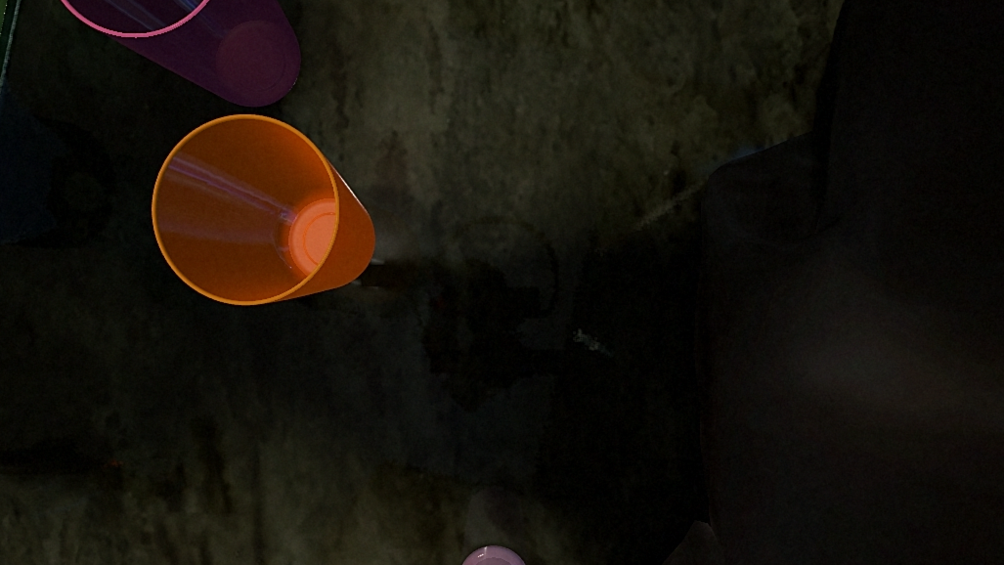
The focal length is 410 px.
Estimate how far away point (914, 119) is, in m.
0.173
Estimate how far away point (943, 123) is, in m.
0.176
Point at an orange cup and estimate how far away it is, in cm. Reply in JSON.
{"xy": [303, 223], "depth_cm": 24.8}
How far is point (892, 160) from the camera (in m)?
0.171
